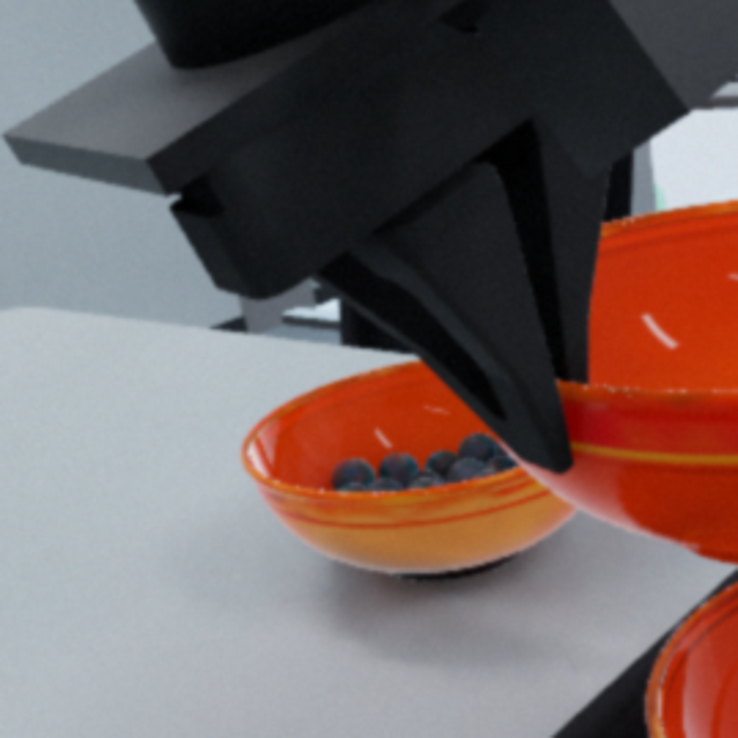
the surface at [396, 429] or the surface at [253, 185] nearer to camera
The surface at [253, 185]
Given the surface at [369, 654] and the surface at [133, 495], return the one closer to the camera.
The surface at [369, 654]
Ranking the surface at [591, 6] and the surface at [78, 94] by distance from the camera, which comes out farther?
The surface at [78, 94]
Estimate the camera's range to the surface at [602, 511].
27.1 cm
Say how far the surface at [396, 429] is from the surface at [591, 6].
48.0 cm
